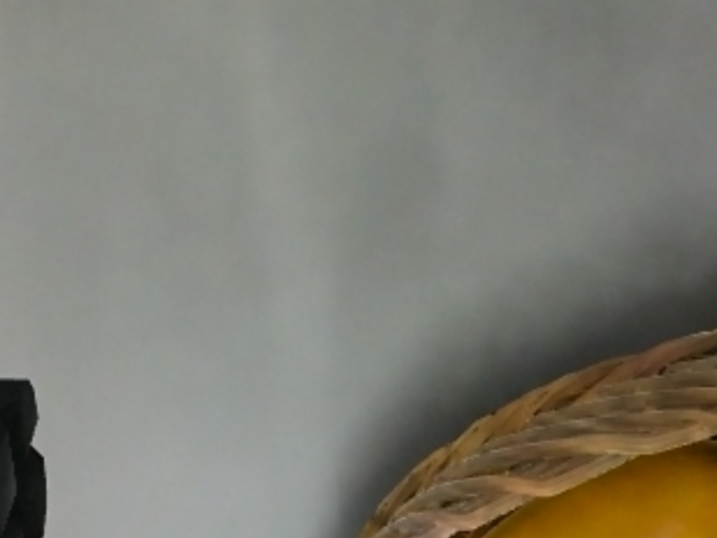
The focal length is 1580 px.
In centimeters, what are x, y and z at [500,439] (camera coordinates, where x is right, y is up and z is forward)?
(2.9, -3.5, 32.6)

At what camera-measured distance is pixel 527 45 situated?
1.033 feet

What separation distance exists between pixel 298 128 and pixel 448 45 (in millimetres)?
36

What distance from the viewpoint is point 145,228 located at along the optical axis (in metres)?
0.339

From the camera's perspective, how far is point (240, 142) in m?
0.328

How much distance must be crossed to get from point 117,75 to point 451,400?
4.15 inches

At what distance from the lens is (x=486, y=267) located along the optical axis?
13.44 inches

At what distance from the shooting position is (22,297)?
0.350 m

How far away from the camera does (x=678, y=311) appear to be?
346 millimetres

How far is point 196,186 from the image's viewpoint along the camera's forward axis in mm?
334

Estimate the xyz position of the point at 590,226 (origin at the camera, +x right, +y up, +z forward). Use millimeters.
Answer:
(49, 9, 335)

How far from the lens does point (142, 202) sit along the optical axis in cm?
33.6

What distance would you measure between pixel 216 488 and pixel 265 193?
8.1 cm

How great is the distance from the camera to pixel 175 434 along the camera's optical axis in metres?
0.367

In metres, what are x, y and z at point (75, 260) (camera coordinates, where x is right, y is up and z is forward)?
(-0.061, 0.002, 0.344)

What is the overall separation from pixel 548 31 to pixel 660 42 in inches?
0.87

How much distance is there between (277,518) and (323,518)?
1.1 centimetres
